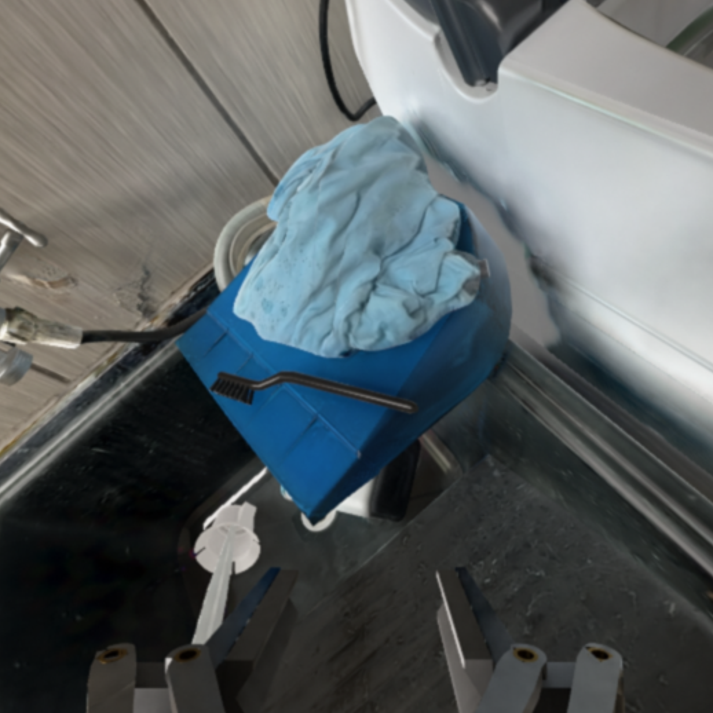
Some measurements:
Question: How far into the scene is the light blue cloth at (x=325, y=278), counting from the camera? In cm, please.
Answer: 27.6

Question: How far into the scene is the black cleaning brush at (x=231, y=391), counting from the camera? In cm, please.
Answer: 32.5

Question: How far into the scene is the long-handled plastic strainer at (x=209, y=615), counting from the camera? In cm, please.
Answer: 47.9

Question: How far into the scene is the point at (x=88, y=554), counting from the camera? In cm, please.
Answer: 57.0

Question: How far into the scene is the point at (x=494, y=658), counting from the camera? In cm, please.
Answer: 10.9

Question: How far into the scene is the point at (x=33, y=642), counting from the camera? In cm, please.
Answer: 45.7

Question: How far off is the point at (x=402, y=108) from whoever took this picture? In cm, please.
Answer: 39.2

Question: Estimate the true distance between the light blue cloth at (x=325, y=278) and the black cleaning brush at (x=231, y=391). In cm, please.
Answer: 11.5

